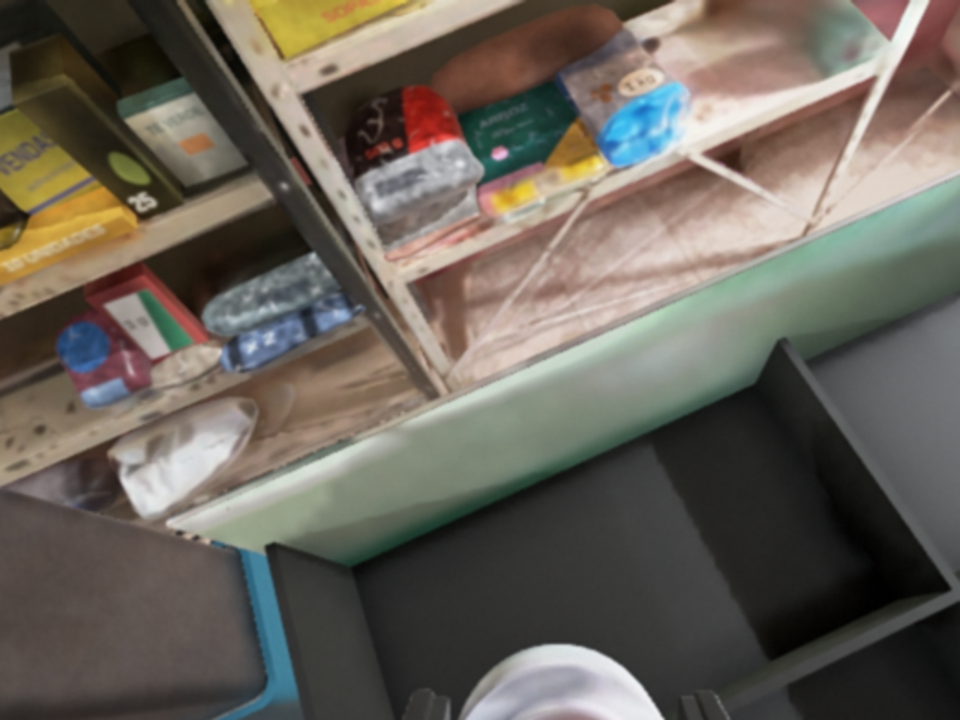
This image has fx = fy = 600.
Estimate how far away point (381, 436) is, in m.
0.144
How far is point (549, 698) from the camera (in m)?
0.114
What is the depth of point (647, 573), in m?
0.210
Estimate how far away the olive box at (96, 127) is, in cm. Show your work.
True span ≈ 6.7 cm
Edge pixels: (68, 153), (117, 109)
Apparent span = √((117 - 68)² + (153 - 109)²) = 66 px
Depth = focal length × true span / apparent span = 600 × 6.7 / 66 = 60.9 cm
